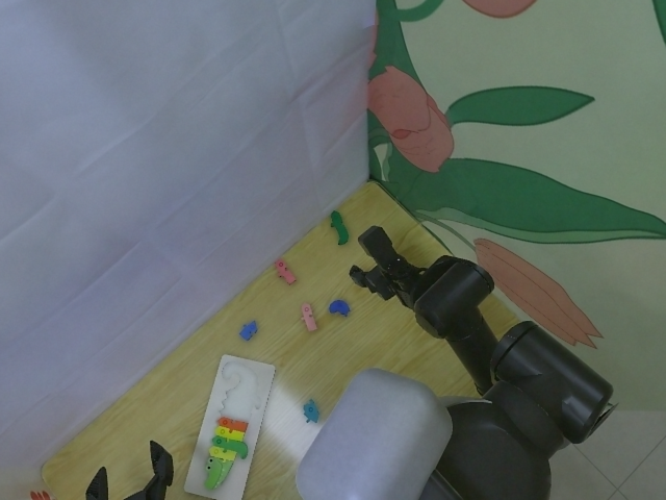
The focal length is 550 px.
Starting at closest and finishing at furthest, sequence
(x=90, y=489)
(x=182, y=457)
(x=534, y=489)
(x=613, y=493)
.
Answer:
(x=534, y=489), (x=90, y=489), (x=182, y=457), (x=613, y=493)

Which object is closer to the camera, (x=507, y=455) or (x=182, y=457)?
(x=507, y=455)

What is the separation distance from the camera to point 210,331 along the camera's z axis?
1280 millimetres

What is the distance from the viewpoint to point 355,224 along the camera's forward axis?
1.338m

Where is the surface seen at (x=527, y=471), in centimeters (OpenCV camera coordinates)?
(21.5, 24.5, 61.3)

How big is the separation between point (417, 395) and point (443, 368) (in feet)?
2.412

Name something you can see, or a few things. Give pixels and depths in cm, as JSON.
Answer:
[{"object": "wooden crocodile puzzle board", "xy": [248, 376], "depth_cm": 124.6}]

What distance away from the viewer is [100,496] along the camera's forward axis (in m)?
0.944

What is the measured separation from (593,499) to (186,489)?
1.377 m

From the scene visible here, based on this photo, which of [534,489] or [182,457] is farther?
[182,457]

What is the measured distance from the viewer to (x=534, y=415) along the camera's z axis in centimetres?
64.3

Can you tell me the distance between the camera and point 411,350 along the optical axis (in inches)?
49.29

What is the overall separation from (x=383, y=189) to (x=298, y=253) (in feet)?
0.867

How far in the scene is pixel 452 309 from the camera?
883 mm

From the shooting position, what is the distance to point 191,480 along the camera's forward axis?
1.188 meters

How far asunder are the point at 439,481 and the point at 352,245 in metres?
0.822

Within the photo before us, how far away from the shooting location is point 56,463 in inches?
47.78

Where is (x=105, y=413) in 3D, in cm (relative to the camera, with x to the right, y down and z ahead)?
(-51.1, 36.6, 123.9)
